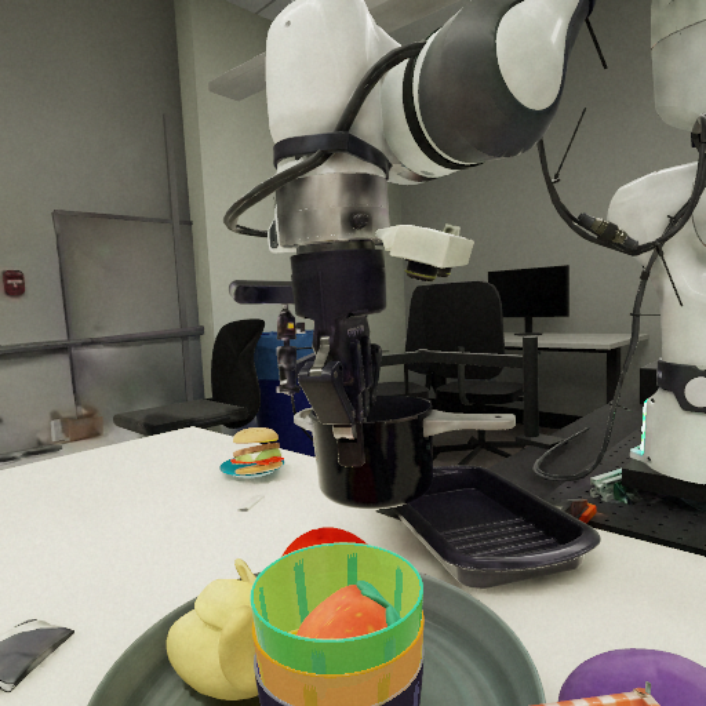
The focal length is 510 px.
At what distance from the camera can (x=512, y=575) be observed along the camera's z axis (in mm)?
438

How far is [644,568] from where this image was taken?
456 mm

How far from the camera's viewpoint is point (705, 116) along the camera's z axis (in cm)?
52.7

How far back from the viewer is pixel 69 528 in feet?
1.965

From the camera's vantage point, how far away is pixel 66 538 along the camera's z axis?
0.573m

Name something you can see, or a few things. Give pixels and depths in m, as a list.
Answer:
- black baking tray [468,516]: 0.575 m
- orange cup [306,684]: 0.199 m
- green cup [403,589]: 0.252 m
- toy hamburger [247,455]: 0.714 m

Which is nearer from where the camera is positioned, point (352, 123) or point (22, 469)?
point (352, 123)

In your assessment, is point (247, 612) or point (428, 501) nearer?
point (247, 612)

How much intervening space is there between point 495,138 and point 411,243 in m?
0.090

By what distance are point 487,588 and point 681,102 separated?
56.9 centimetres

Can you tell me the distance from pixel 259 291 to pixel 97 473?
1.265 ft

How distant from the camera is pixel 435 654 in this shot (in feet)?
1.147

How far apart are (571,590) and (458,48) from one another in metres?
0.418

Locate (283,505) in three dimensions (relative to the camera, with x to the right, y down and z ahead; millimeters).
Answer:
(-87, 190, 639)

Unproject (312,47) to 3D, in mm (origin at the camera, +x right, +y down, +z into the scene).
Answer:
(-28, -208, 349)

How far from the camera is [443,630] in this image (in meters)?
0.368

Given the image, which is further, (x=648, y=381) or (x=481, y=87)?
(x=648, y=381)

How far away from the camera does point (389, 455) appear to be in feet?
1.411
